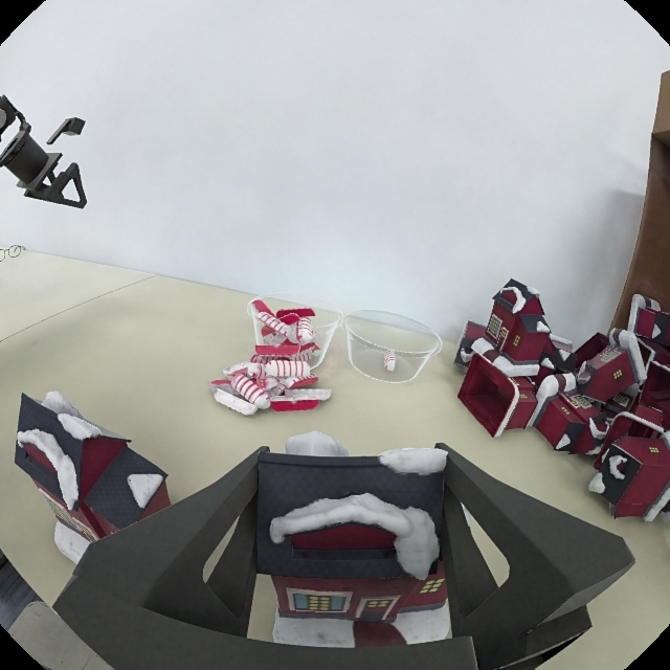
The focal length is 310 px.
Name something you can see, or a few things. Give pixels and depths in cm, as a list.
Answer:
- dark red house [485,402]: 37.9 cm
- clear plastic bowl [401,356]: 35.9 cm
- toy house [627,478]: 18.0 cm

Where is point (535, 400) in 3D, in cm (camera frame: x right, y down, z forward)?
(25.2, 8.2, 32.0)

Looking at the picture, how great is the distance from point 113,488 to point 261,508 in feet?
0.329

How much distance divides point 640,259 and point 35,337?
40.60 inches

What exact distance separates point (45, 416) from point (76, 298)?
541 mm

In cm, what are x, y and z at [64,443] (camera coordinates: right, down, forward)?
(-13.2, 5.3, 10.1)

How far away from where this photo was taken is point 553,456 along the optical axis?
29.1 centimetres

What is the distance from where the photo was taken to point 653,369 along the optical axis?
263 millimetres

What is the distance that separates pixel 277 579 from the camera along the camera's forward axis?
0.276 ft

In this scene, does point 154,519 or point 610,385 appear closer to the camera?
point 154,519

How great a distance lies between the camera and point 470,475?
2.83 inches

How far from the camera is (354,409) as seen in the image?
33.8 centimetres

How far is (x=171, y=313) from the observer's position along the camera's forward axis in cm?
48.3

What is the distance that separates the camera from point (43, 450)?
0.093 metres

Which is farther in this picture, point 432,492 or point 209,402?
point 209,402

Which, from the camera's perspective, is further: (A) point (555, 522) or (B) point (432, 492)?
(B) point (432, 492)

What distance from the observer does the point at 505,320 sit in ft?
1.218

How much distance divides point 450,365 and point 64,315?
691mm
